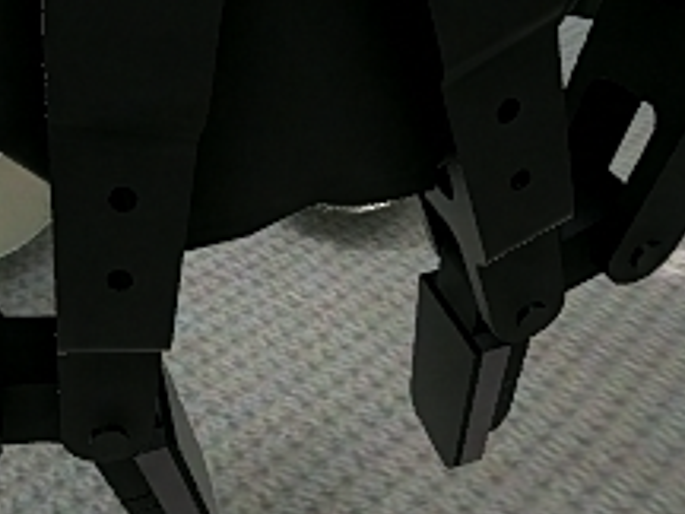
farther from camera: point (458, 379) or point (137, 264)? Answer: point (458, 379)
Which is the more distant of point (578, 249) and point (388, 182)? Answer: point (578, 249)
I'm wondering how far point (578, 249) is from point (137, 264). Answer: around 6.8 cm
Looking at this photo, what's the depth of point (562, 157)? Answer: around 7.2 cm
how far between point (388, 182) and point (458, 379) Answer: around 4.7 cm
Find the depth of point (65, 382). Answer: around 7.2 cm
Find the depth of point (36, 375). Answer: around 7.8 cm
